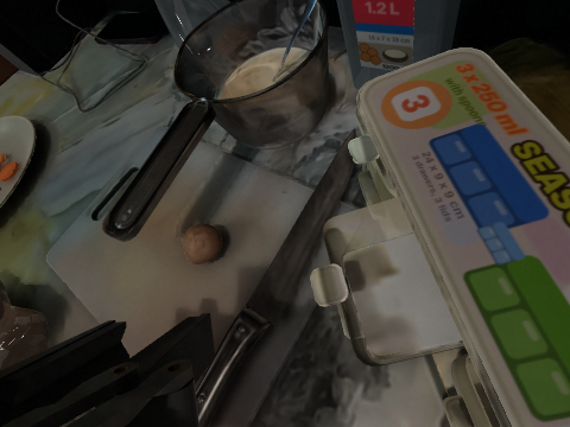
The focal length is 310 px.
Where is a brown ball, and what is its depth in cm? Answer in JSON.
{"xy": [195, 243], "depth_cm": 25.2}
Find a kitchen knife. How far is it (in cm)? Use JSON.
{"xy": [244, 333], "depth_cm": 22.0}
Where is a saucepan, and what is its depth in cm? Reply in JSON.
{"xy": [284, 109], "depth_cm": 26.6}
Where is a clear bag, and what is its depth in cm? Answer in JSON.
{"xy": [182, 1], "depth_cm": 37.3}
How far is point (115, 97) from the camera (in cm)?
47.2
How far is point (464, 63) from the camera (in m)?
0.193
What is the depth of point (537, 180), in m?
0.146
